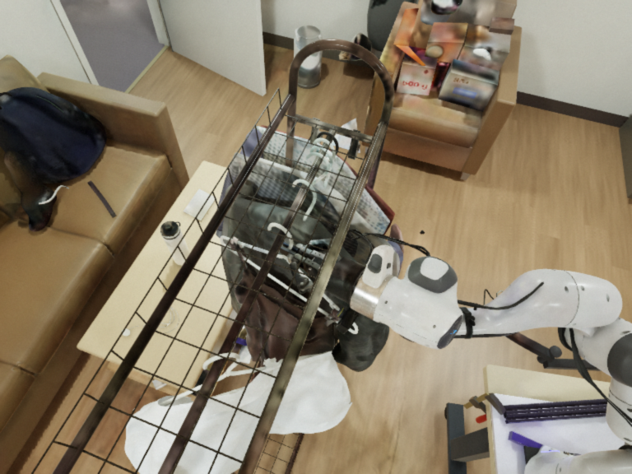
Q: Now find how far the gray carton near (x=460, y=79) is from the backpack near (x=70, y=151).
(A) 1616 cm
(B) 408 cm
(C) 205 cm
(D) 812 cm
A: C
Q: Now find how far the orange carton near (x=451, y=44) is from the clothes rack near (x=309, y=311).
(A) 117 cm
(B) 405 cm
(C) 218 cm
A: C
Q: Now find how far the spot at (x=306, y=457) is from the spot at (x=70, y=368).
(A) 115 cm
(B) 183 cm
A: A
